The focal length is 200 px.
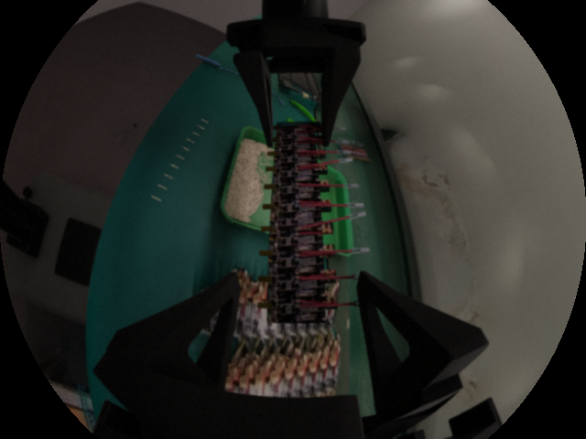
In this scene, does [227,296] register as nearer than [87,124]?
Yes

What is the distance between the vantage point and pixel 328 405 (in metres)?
0.03

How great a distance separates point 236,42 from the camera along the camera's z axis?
107 millimetres

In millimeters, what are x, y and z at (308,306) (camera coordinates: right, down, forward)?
(8, 49, 106)

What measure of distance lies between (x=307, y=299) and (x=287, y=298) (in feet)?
0.04

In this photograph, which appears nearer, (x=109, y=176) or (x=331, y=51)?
(x=331, y=51)

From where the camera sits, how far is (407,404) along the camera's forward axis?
0.134ft

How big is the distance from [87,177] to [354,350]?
1193mm

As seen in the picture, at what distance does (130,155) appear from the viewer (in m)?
0.76

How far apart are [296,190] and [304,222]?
0.98 inches

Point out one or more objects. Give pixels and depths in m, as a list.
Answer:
- circuit board panel (298, 174): 0.146 m
- green tray (258, 217): 0.256 m

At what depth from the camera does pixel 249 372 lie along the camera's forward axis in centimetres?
14.6

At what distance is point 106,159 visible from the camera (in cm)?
66.6

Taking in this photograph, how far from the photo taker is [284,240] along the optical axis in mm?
126

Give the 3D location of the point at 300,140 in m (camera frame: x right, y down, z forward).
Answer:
(0.007, -0.066, 0.161)

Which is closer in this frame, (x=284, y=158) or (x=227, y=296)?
(x=227, y=296)

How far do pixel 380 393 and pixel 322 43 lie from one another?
0.668ft

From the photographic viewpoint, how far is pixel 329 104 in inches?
5.08
